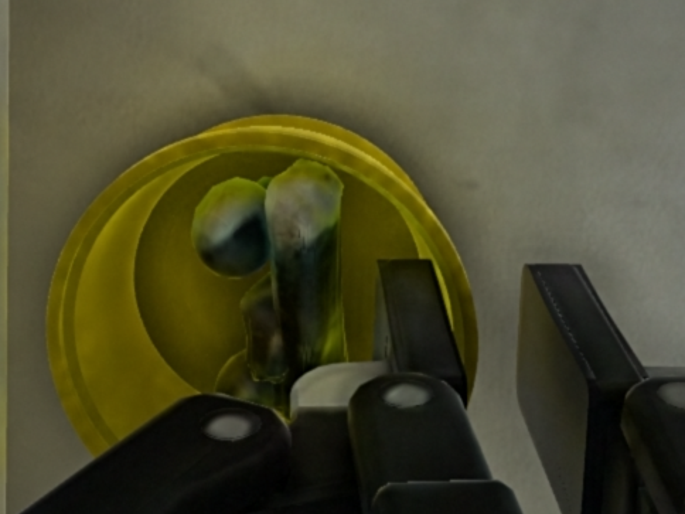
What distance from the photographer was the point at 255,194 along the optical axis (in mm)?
171

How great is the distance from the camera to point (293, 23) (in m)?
0.191

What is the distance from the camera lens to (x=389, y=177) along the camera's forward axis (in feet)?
0.522

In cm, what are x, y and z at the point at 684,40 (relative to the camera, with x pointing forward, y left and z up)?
(18.9, -5.2, 3.3)

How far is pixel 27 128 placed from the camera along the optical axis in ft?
0.648

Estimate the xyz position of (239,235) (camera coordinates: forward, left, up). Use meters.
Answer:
(0.171, 0.014, 0.003)

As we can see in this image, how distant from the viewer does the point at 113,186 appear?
6.33 inches

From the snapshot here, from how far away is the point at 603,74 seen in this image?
0.191 m

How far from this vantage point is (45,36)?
193 mm

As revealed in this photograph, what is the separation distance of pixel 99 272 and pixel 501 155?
0.066 meters

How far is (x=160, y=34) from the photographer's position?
192mm

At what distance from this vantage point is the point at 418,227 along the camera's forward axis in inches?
6.47

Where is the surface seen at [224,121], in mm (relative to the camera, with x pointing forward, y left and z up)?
(196, 19, 22)
